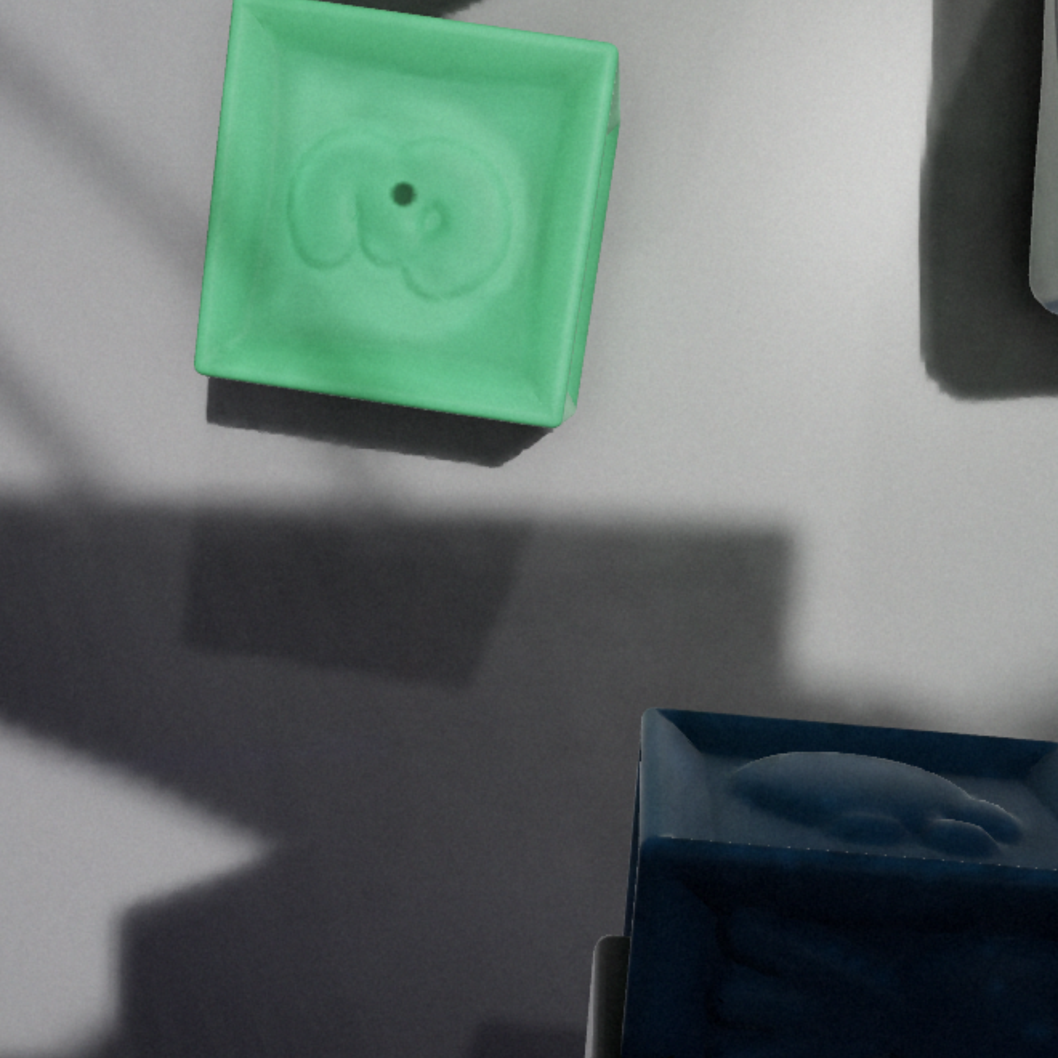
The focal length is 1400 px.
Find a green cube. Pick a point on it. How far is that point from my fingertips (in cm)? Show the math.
Where the fingertips would meet: at (843, 1018), depth ≈ 16.3 cm
Green cube: at (417, 233), depth ≈ 20.1 cm
Forward = object depth - fingertip depth = 20.1 - 16.3 = 3.8 cm
Right of the fingertips ≈ -5.4 cm
Down from the fingertips ≈ -10.1 cm
Distance = √(forward² + right² + down²) = √(3.8² + (-5.4)² + (-10.1)²) = 12.1 cm
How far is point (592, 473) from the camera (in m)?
0.26
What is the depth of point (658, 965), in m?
0.13
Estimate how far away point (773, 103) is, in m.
0.24
